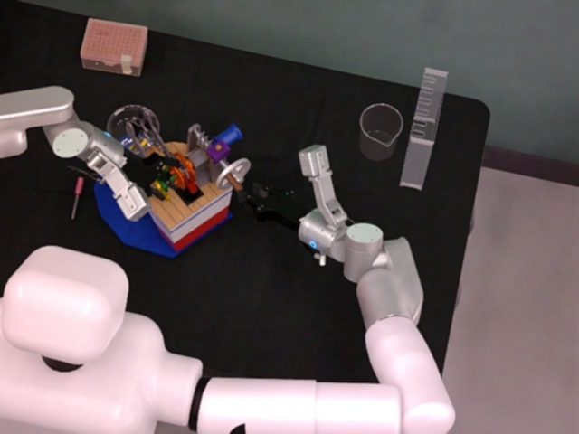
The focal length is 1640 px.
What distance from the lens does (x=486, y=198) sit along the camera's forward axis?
12.802ft

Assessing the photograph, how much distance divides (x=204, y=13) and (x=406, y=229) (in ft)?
2.817

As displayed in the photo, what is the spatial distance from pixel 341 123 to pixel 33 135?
58.2 centimetres

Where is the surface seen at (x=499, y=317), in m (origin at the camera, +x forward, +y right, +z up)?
(3.770, 0.484, -0.232)

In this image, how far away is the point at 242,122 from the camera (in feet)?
10.192

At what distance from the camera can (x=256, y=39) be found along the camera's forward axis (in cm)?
366.7

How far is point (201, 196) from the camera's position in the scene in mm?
2898

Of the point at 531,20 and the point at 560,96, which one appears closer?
the point at 531,20

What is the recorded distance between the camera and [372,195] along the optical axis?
120.15 inches

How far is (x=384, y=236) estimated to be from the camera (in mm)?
3017

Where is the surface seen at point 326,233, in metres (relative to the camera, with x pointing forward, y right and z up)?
(2.639, 0.059, -0.027)

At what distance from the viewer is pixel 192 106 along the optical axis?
3117 mm

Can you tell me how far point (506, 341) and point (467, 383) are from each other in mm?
141

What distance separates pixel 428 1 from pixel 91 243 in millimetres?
911

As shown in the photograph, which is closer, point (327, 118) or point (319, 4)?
point (327, 118)

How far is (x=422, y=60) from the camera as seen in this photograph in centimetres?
359.6

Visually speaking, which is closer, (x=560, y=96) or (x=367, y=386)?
(x=367, y=386)

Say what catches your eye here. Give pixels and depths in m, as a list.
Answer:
- clear plastic pipette stand [427,121]: 2.921 m
- pink pipette tip box [103,47]: 3.103 m
- chain [163,147]: 2.873 m
- purple block [213,152]: 2.817 m
- handwheel [222,183]: 2.824 m
